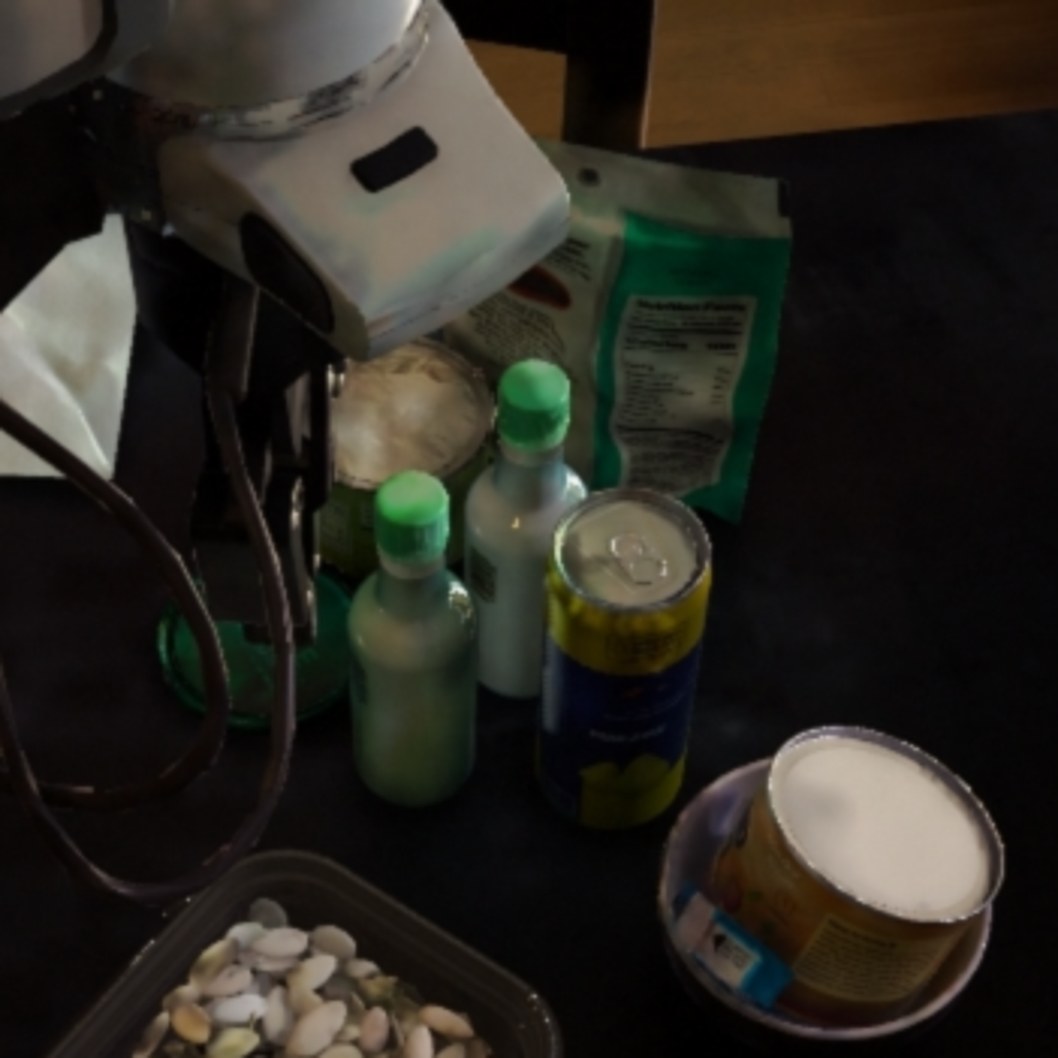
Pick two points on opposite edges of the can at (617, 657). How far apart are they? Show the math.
True size ≈ 5.7 cm
Endpoints: (539, 652), (699, 664)
Size in the image = √((699 - 539)² + (664 - 652)²) = 160 px
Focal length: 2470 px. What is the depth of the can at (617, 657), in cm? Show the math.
Distance from the camera = focal length · true size / size in the image = 2470 · 5.7 / 160 = 88.0 cm
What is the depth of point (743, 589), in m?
1.02
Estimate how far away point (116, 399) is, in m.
1.09
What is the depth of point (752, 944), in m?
0.82
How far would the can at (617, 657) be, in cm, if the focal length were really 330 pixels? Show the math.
Distance from the camera = focal length · true size / size in the image = 330 · 5.7 / 160 = 11.8 cm
